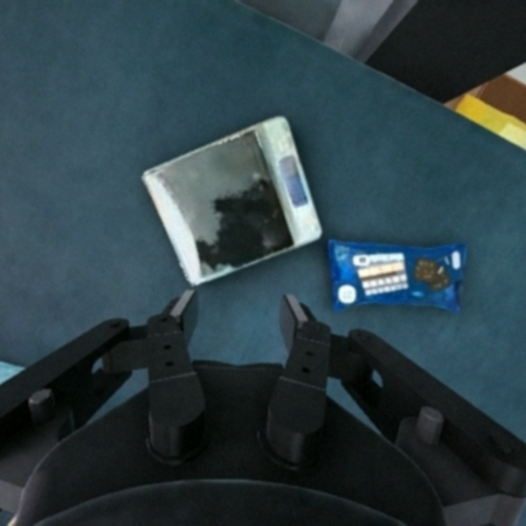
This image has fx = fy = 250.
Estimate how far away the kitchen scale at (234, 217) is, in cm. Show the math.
Actual size ~ 12.3 cm
Edge pixels: (165, 230), (303, 175)
Size in the image = sqrt((303 - 165)**2 + (230 - 175)**2) = 149 px
Depth = focal length * actual size / size in the image = 250 * 12.3 / 149 = 20.6 cm
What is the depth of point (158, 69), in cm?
19.7
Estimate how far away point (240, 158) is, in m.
0.19
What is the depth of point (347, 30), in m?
0.49
